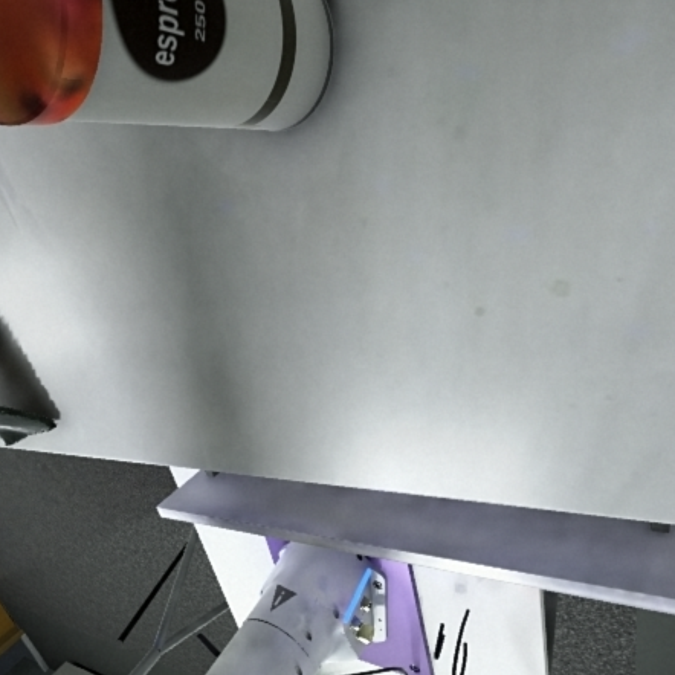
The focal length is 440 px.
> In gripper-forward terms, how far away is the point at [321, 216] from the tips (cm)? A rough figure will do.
roughly 17 cm
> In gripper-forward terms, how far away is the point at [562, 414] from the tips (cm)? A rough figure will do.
roughly 13 cm
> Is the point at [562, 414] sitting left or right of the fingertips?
right
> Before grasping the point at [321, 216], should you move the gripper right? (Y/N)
N
